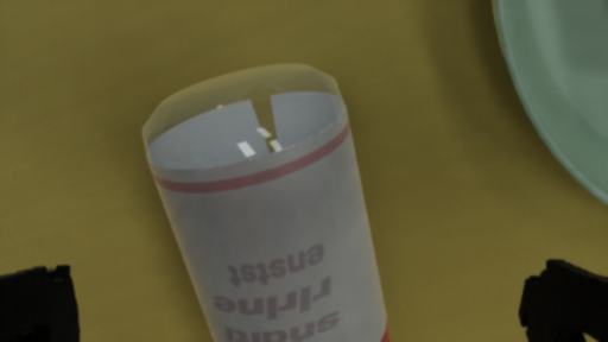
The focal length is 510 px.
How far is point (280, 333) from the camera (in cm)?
14.5
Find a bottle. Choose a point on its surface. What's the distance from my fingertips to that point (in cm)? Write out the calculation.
Where the fingertips would meet: pixel (302, 295), depth: about 9.7 cm
Bottle: pixel (283, 253), depth: about 13.5 cm
Ahead = object depth - fingertip depth = 13.5 - 9.7 = 3.8 cm
Right of the fingertips: about -0.5 cm
Down from the fingertips: about -0.2 cm
Total distance = sqrt(ahead^2 + right^2 + down^2) = sqrt(3.8^2 + (-0.5)^2 + (-0.2)^2) = 3.8 cm
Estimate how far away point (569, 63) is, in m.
0.163
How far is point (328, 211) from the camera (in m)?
0.138
